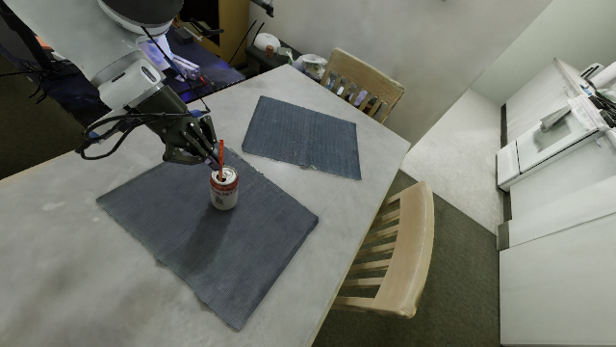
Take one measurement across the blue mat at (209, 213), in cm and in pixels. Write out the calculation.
Real size: about 44.4 cm
Edges: (155, 165), (278, 276)
Apparent size = sqrt((278 - 155)^2 + (276 - 165)^2) = 166 px
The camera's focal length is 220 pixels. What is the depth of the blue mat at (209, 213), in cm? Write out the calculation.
Depth = focal length * real size / apparent size = 220 * 44.4 / 166 = 58.8 cm
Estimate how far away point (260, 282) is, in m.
0.499
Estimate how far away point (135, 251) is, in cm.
47.0
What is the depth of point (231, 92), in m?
0.877
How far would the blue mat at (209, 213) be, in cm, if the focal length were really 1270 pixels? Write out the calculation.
Depth = focal length * real size / apparent size = 1270 * 44.4 / 166 = 339.7 cm
